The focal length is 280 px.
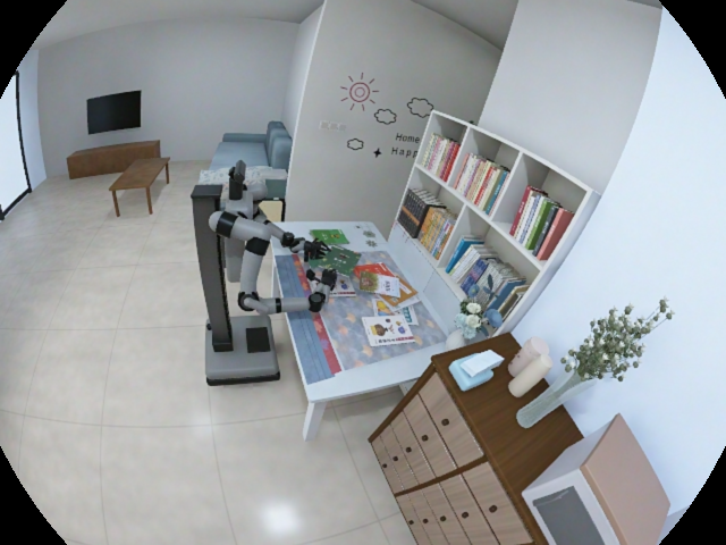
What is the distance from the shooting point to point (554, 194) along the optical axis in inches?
41.19

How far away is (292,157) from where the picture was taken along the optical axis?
2430 millimetres

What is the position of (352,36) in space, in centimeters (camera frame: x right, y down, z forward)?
(-9.4, -204.6, 179.6)

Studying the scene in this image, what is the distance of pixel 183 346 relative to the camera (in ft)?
5.419

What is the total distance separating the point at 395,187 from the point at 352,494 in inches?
114.89

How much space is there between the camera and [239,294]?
1003mm

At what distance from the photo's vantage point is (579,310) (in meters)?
0.842

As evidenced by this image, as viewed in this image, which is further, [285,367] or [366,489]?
[285,367]

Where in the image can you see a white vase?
(455, 340)

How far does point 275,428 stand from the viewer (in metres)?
1.434

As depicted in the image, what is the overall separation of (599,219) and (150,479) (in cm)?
246.1

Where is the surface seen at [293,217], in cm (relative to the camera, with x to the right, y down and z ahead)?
(-74.1, -58.4, 284.0)

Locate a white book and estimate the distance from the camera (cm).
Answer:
(387,333), 127.3 cm

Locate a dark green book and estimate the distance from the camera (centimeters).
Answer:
(332, 260), 141.6 centimeters

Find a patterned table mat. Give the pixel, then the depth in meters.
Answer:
(348, 326), 1.265 meters

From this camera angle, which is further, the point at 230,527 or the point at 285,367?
the point at 285,367

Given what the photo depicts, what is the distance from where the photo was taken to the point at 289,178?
2.540 metres

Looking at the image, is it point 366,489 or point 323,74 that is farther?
point 323,74

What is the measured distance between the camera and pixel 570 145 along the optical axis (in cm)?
94.9

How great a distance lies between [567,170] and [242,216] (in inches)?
57.52

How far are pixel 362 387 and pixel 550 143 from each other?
4.696ft
